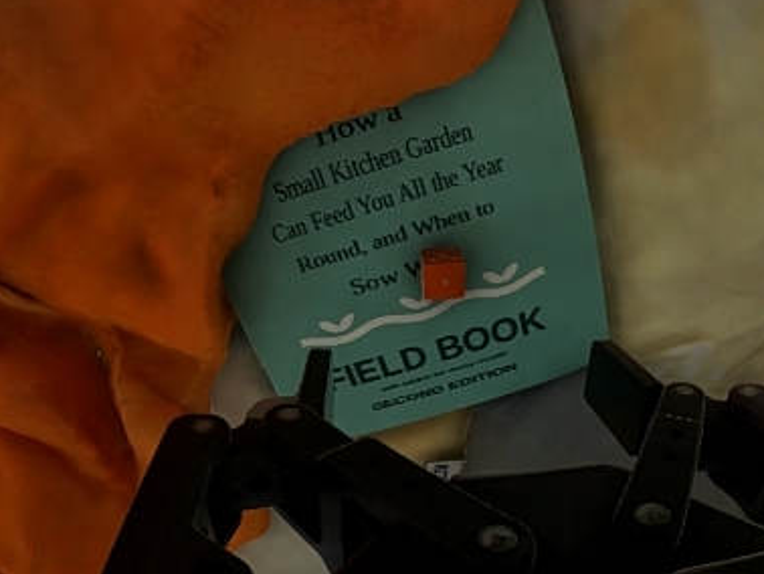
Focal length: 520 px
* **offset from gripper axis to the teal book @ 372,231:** Left: 0.028 metres; up: 0.034 metres.
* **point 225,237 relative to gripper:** Left: 0.084 metres; up: 0.034 metres; forward: 0.036 metres.
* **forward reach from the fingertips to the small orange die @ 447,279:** 0.037 metres.
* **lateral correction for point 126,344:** Left.
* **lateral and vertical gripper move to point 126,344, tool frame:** Left: 0.142 metres; down: 0.020 metres.
